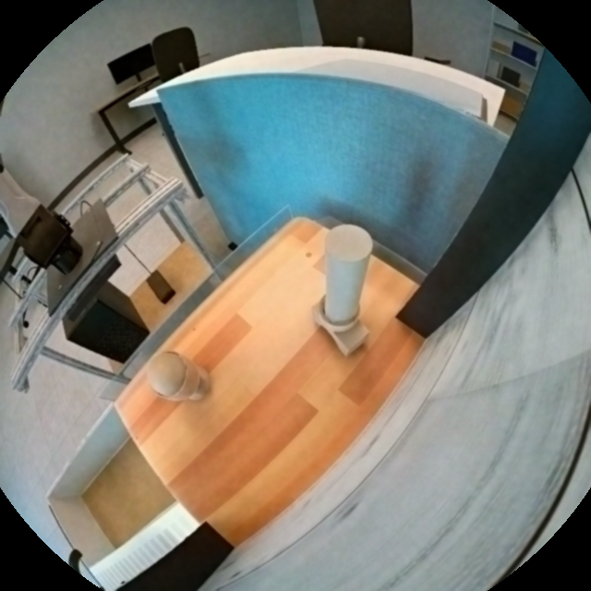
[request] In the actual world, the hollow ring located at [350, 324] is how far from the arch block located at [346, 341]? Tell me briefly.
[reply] Close to 1.9 cm.
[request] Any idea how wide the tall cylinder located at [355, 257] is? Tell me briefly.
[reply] Somewhere near 2.7 cm.
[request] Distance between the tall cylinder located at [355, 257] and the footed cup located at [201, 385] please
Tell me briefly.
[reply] Just about 21.5 cm.
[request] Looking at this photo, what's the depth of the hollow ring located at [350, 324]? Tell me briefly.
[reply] Roughly 22.3 cm from the viewpoint.
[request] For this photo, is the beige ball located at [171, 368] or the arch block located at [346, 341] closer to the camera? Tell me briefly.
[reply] Going with the beige ball.
